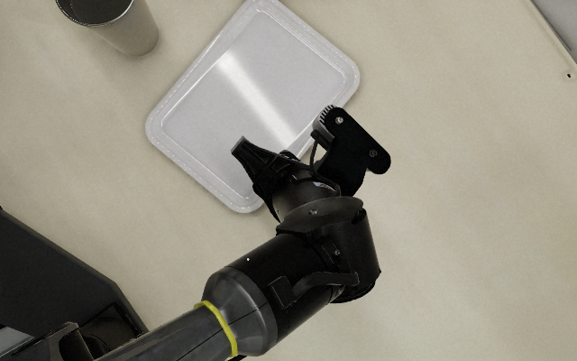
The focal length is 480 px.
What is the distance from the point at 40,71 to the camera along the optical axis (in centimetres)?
66.0

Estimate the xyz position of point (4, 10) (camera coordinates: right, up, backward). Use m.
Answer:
(-0.391, 0.234, -0.666)

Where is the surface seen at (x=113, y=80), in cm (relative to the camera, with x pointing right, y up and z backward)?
(-24.0, 13.6, -66.0)

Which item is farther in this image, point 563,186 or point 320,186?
point 563,186

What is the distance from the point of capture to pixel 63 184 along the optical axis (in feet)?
2.132

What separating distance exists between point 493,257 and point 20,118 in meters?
0.666

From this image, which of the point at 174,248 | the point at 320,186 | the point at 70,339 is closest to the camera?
the point at 320,186

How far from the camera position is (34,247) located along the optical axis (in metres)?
0.610

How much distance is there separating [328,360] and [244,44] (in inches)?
17.26

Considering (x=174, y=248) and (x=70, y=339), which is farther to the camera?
(x=174, y=248)

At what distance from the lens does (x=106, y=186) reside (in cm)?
65.0

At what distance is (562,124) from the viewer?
25.94 inches

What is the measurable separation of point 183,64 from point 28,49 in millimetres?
214

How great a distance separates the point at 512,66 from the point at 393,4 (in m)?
0.184

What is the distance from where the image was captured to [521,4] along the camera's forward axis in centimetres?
67.0

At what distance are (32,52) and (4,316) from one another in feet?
1.147

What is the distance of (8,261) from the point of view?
1.994 feet

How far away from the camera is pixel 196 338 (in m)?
0.258

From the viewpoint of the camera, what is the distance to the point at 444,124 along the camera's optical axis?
0.658 meters

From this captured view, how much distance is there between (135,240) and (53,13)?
13.14 inches

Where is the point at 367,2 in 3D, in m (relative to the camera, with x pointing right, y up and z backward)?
(0.109, 0.247, -0.669)

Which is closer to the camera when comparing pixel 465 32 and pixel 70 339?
pixel 70 339

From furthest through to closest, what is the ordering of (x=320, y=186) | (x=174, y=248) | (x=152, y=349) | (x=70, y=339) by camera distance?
(x=174, y=248), (x=70, y=339), (x=320, y=186), (x=152, y=349)
